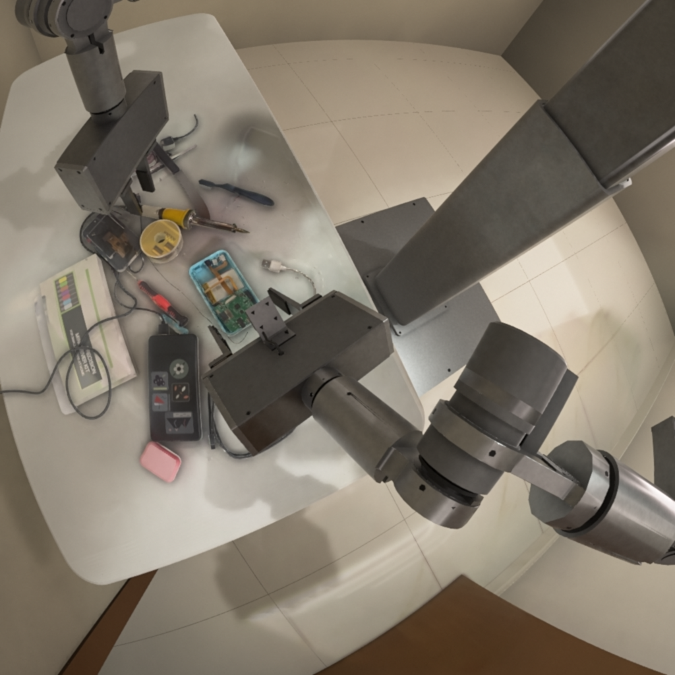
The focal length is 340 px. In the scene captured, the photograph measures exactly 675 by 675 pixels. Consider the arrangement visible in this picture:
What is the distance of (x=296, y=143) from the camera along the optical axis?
144.9 cm

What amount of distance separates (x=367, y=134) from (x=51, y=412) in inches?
69.40

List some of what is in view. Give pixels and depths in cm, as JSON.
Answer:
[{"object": "black power bank", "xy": [180, 403], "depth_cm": 40.9}, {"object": "white screwdriver box", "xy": [67, 306], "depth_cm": 38.3}, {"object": "solder spool", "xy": [169, 245], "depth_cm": 44.3}, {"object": "black phone", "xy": [97, 233], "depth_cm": 42.7}]

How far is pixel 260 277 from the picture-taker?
48.9 centimetres

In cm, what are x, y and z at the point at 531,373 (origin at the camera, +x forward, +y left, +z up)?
(16.2, -10.3, -1.9)

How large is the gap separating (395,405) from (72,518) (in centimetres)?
51.3

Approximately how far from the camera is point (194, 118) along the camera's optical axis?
526mm

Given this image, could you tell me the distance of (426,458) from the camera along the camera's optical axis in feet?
0.607

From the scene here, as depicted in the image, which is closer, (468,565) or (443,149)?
(468,565)

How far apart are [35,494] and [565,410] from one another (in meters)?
2.010

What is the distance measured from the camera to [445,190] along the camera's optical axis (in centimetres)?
160.3

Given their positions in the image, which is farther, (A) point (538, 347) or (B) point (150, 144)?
(B) point (150, 144)

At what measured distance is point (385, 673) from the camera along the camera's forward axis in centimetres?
80.9

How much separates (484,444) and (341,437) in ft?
0.344

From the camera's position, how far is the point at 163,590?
901mm

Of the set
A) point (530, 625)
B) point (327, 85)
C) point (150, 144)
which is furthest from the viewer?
point (327, 85)

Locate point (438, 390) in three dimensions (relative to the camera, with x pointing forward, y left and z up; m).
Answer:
(1.334, -0.406, -0.213)

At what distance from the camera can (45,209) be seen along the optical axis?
0.420 metres
